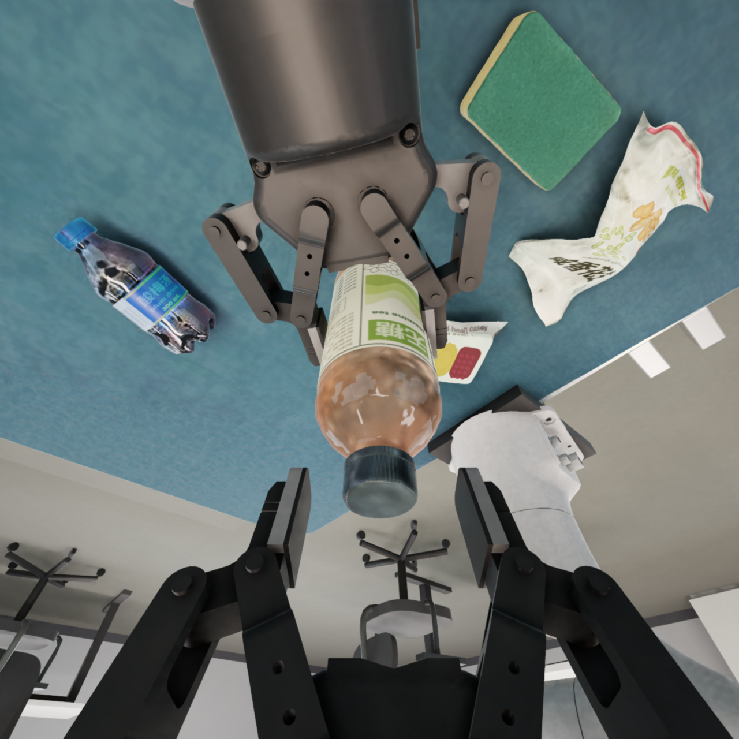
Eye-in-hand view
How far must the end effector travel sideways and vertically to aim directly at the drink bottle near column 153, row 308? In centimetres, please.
21.4 centimeters left and 1.0 centimeters up.

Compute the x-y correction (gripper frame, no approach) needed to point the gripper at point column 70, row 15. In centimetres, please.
The in-plane displacement from the gripper axis to point column 70, row 15 amounts to 21.8 centimeters left and 22.2 centimeters up.

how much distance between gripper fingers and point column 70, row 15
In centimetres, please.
38.5 centimeters away.

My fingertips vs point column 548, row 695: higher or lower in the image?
The fingertips are higher in the image.

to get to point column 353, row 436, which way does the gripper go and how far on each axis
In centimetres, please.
Move the gripper 1.3 centimeters left, 1.4 centimeters up and 1.5 centimeters forward.

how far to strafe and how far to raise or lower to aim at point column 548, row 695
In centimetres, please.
About 15.1 centimeters right and 28.5 centimeters down.

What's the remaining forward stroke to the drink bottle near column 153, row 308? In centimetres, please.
22.2 centimeters or so.

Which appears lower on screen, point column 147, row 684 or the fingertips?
In the photo, point column 147, row 684 appears lower than the fingertips.

